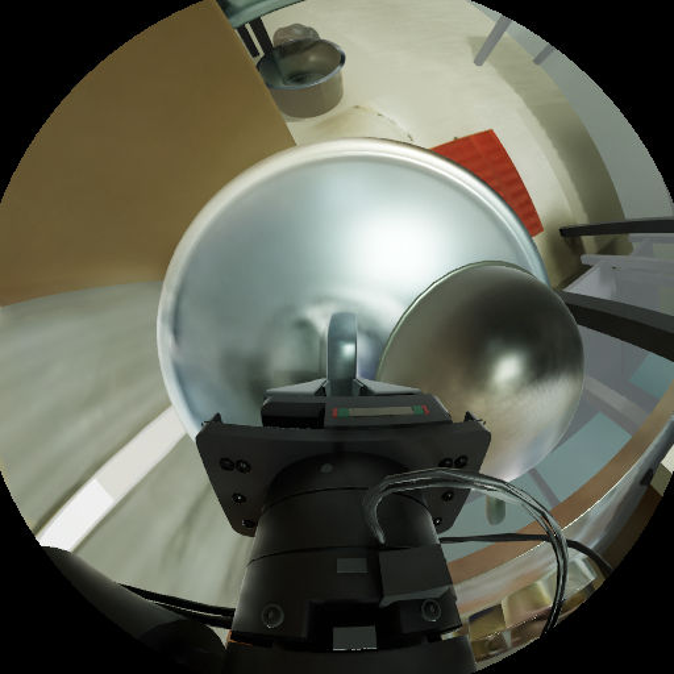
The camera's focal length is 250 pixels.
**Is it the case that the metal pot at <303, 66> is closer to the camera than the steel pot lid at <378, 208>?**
nope

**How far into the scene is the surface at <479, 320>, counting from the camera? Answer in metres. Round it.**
0.13m or so.

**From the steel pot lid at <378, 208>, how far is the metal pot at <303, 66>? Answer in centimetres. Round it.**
Looks like 111cm.

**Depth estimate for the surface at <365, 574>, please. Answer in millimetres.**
32mm from the camera.

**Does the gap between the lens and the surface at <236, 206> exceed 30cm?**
nope

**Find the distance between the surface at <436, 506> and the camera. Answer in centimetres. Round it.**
The camera is 8cm from the surface at <436, 506>.

